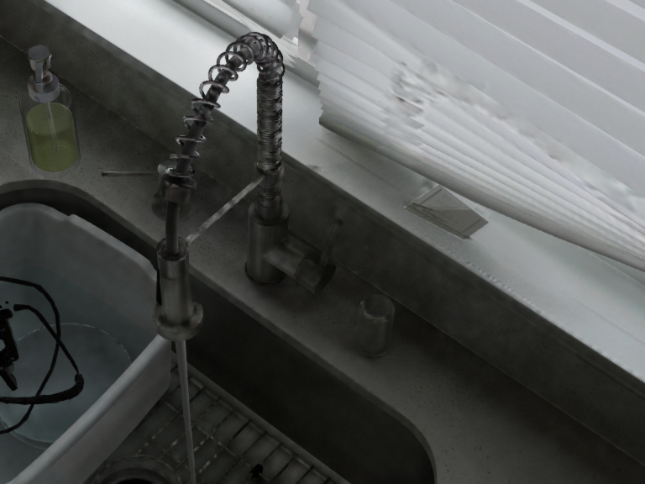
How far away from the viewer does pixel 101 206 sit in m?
1.683

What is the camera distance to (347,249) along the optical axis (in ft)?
5.269

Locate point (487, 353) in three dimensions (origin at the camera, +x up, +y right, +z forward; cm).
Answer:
(-13.2, 19.6, 154.2)

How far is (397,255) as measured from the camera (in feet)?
5.062

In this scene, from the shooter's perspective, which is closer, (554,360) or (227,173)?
(554,360)

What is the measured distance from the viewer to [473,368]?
154.2 centimetres

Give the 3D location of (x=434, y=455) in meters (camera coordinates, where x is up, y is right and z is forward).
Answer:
(-0.240, 0.126, 1.467)

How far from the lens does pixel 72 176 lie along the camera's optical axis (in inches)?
66.97

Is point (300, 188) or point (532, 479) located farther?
point (300, 188)

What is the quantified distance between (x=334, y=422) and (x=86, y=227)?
0.405 metres

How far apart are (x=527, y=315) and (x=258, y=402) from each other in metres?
0.465

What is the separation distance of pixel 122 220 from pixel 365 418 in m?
0.405

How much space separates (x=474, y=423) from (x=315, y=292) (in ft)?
0.790

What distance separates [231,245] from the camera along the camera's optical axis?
164.1 centimetres

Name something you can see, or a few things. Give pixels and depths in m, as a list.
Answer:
- tap faucet (274, 262): 1.554 m
- soap dispenser bottle (61, 156): 1.667 m
- flat translucent panel (445, 215): 1.462 m
- soap dispenser pump (41, 92): 1.591 m
- metal sink grid (255, 474): 1.681 m
- tap lever (314, 267): 1.532 m

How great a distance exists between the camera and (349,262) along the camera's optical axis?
1619mm

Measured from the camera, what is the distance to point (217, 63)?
1227 mm

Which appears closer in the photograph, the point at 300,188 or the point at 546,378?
the point at 546,378
